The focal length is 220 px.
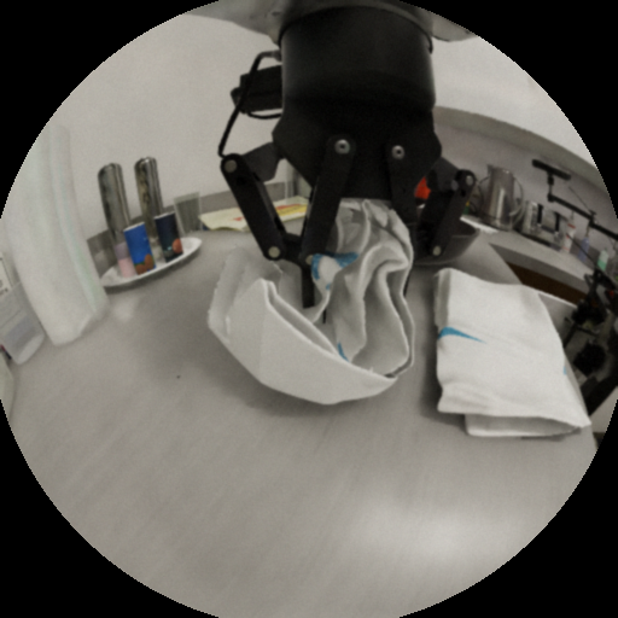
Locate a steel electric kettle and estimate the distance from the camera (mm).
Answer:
(495, 209), 635 mm

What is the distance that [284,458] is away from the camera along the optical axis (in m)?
0.099

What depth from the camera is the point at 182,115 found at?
1.235 feet

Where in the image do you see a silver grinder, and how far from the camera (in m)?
(115, 180), 0.226 m

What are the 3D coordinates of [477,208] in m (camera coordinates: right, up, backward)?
(0.882, 0.528, -0.841)

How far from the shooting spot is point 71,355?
151mm

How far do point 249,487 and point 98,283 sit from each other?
32.7cm

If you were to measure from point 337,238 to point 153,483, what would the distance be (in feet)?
0.566

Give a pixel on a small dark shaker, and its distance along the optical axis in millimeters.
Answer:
[169, 255], 341 millimeters

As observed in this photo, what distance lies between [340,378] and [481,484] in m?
0.108

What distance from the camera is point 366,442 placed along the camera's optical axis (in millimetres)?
105

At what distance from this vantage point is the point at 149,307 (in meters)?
0.230

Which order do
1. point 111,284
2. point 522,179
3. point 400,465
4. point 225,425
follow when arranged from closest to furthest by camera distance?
point 400,465, point 225,425, point 111,284, point 522,179

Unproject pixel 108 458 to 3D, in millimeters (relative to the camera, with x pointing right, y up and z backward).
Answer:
(-133, -99, -78)

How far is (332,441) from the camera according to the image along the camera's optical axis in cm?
10.7

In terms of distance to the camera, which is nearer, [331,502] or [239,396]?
[331,502]

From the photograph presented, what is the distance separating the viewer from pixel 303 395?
0.315 ft

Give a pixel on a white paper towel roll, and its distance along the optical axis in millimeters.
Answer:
(68, 310), 159 millimeters

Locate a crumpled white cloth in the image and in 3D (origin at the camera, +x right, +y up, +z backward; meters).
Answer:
(362, 239), at (0.024, 0.031, -0.095)

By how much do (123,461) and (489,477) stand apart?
0.721 feet

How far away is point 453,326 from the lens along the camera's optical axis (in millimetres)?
141

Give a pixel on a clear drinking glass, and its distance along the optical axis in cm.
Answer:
(188, 209), 45.0 cm

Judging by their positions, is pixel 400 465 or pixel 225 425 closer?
pixel 400 465
